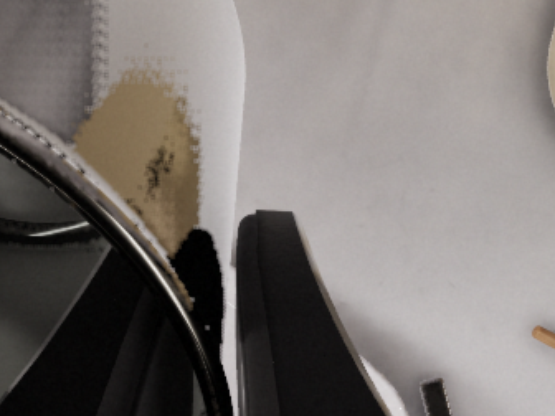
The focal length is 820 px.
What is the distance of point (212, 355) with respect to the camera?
0.07m

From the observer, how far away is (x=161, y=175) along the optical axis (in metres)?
0.07

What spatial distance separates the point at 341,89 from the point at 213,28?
21.7 centimetres

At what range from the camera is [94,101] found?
69 millimetres

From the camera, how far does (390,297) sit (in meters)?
0.33

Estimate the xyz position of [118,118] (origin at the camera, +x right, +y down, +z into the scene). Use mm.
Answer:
(-14, -8, 70)

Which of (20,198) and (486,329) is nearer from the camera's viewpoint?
(20,198)

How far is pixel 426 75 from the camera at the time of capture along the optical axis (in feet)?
1.06

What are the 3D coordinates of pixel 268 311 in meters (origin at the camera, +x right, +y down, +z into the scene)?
(-0.001, 0.009, 0.069)

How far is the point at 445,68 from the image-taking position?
0.33m

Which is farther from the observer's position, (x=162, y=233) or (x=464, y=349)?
(x=464, y=349)

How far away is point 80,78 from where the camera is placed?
69mm

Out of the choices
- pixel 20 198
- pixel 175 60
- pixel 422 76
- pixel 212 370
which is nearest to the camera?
pixel 212 370

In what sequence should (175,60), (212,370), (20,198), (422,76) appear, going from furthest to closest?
(422,76)
(20,198)
(175,60)
(212,370)

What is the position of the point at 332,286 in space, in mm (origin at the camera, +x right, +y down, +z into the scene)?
(22, 31, 327)

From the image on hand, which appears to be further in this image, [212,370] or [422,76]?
[422,76]

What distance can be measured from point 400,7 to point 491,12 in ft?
0.12

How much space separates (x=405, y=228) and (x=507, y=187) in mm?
45

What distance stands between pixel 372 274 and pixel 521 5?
12.2 centimetres

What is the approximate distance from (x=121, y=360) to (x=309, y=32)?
268 millimetres

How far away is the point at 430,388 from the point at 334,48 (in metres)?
0.14

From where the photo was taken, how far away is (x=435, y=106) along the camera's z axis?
0.33m

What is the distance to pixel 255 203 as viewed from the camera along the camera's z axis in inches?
12.64
